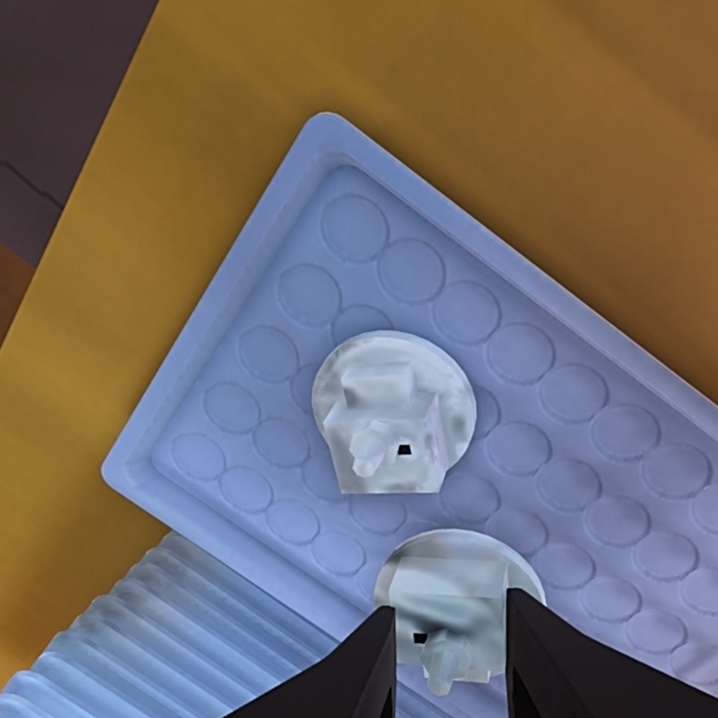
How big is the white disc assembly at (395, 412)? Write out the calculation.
Real size ≈ 3.3 cm
Endpoints: (313, 412), (476, 412)
Apparent size = 476 - 313 = 163 px
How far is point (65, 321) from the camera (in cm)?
18.7
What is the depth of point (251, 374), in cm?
16.5
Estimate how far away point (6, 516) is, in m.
0.223
